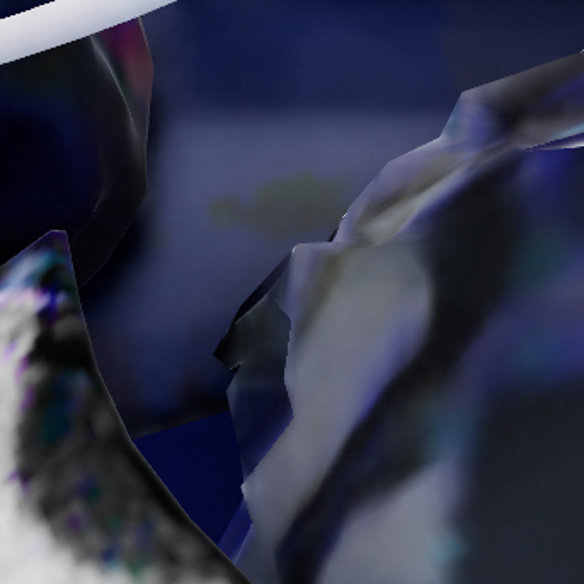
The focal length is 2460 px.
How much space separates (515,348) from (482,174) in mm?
23

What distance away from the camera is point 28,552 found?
1.061 ft

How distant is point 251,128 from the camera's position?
408 millimetres

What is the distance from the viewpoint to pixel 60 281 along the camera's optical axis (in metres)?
0.357

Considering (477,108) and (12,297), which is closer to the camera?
(477,108)

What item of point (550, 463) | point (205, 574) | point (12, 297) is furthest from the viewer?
point (12, 297)

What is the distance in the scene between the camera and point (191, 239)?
40.2 cm

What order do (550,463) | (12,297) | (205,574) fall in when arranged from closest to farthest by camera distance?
(550,463)
(205,574)
(12,297)

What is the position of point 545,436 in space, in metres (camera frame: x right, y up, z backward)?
(0.029, -0.017, -0.283)

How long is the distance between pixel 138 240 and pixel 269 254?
0.022 metres

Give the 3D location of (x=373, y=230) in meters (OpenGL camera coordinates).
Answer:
(0.010, 0.008, -0.312)

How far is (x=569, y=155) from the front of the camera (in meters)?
0.283

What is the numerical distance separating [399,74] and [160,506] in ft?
0.380

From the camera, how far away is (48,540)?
1.059ft

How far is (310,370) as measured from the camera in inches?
12.73

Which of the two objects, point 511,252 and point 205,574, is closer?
point 511,252

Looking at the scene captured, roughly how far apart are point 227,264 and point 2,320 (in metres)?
0.053

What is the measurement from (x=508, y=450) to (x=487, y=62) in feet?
0.431

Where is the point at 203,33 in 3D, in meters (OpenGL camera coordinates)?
(-0.015, 0.044, -0.416)

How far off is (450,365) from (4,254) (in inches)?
4.30

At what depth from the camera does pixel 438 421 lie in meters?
0.292

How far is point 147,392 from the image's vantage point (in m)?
0.395
